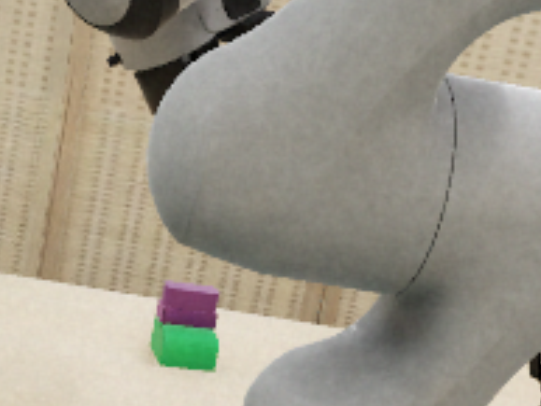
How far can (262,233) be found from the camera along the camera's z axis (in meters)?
0.534

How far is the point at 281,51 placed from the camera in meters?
0.528

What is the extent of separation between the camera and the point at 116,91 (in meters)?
1.997

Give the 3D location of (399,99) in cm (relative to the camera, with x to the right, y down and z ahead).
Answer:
(5.3, -4.3, 51.4)

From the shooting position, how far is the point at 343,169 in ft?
1.712

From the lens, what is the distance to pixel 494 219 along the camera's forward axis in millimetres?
542

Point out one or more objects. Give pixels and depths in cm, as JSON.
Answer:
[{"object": "green toy block", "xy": [172, 354], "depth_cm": 125.0}]

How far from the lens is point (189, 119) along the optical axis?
53.1cm

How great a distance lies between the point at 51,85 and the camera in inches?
78.34

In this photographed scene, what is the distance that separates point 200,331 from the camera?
1.276 meters

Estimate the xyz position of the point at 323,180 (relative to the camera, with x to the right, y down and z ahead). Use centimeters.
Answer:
(2.2, -0.9, 52.2)

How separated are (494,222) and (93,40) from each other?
1520 millimetres
